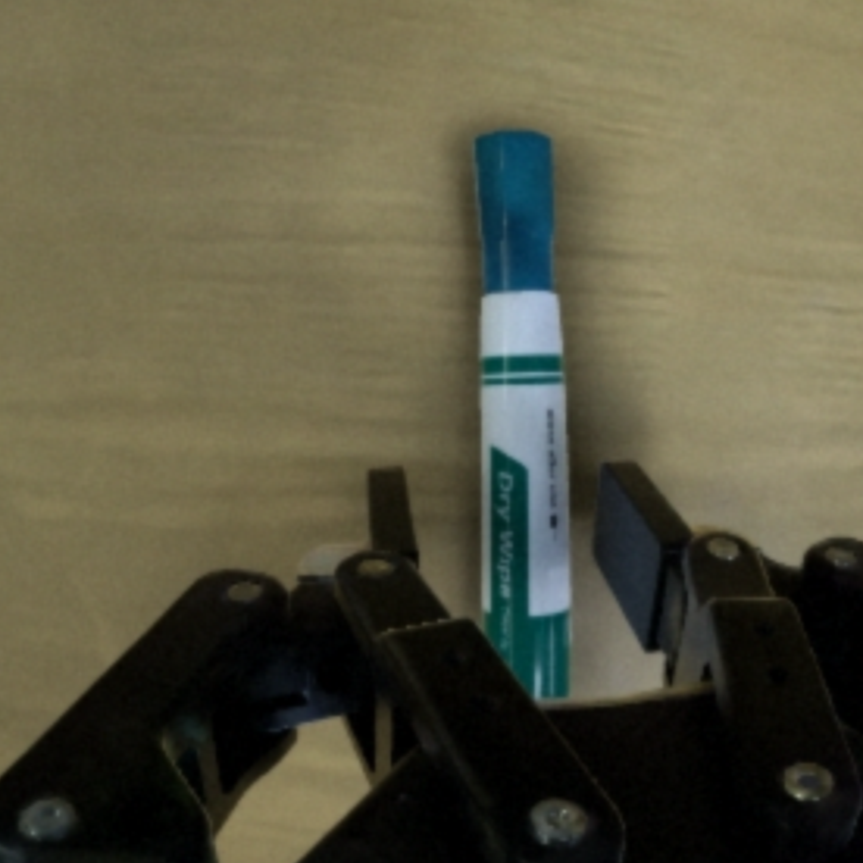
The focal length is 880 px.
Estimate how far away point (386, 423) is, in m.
0.188
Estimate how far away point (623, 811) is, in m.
0.078
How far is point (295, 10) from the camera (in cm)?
19.0
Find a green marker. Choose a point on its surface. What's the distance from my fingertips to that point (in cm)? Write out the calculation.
Where the fingertips would meet: pixel (499, 506), depth ≈ 17.2 cm
Green marker: pixel (523, 536), depth ≈ 16.9 cm
Forward = object depth - fingertip depth = 16.9 - 17.2 = -0.3 cm
Right of the fingertips ≈ 0.5 cm
Down from the fingertips ≈ 0.6 cm
Total distance = √(forward² + right² + down²) = √((-0.3)² + 0.5² + 0.6²) = 0.8 cm
